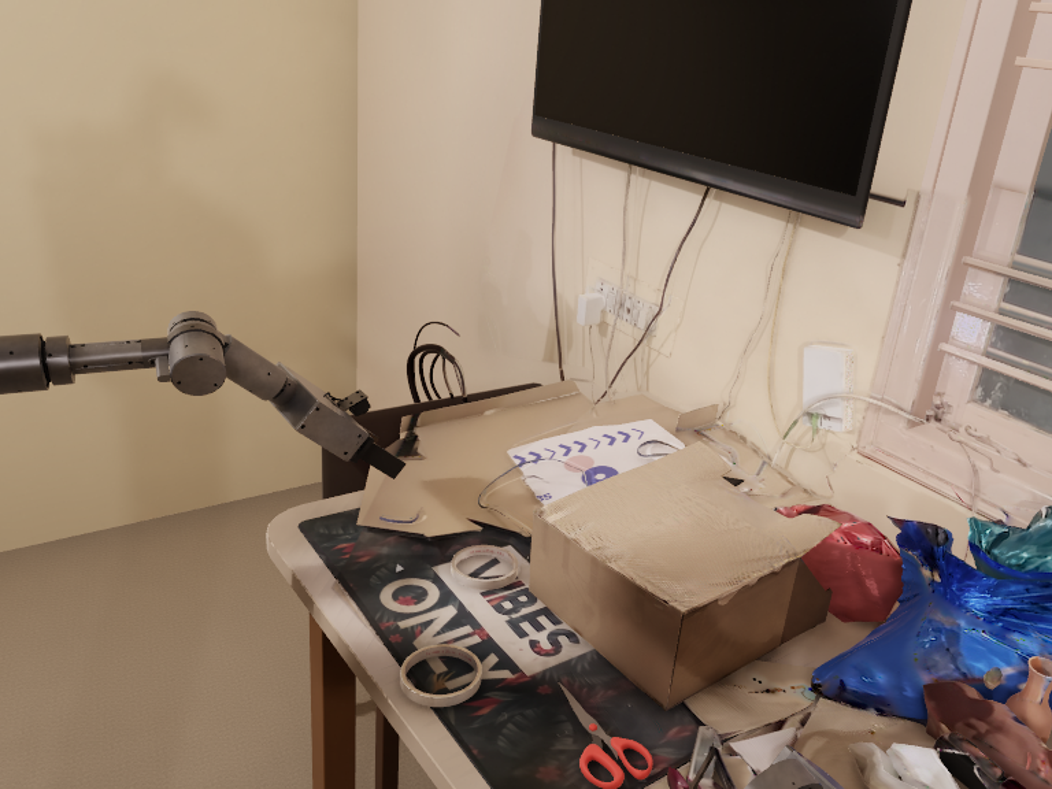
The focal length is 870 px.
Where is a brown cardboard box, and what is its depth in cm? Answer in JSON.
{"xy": [599, 552], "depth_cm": 97.4}
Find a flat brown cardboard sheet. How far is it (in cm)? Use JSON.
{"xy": [443, 452], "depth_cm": 138.2}
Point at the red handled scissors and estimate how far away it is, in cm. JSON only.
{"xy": [592, 749], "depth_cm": 84.8}
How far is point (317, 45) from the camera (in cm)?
226.4
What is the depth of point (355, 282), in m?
2.570
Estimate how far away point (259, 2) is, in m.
2.142
